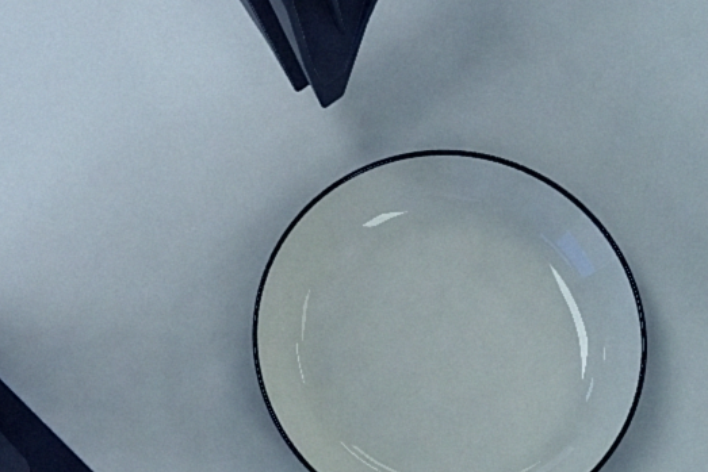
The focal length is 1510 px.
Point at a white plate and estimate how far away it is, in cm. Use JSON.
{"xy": [391, 327], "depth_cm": 72.3}
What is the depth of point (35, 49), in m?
0.803
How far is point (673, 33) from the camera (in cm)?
78.6
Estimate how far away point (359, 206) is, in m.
0.737
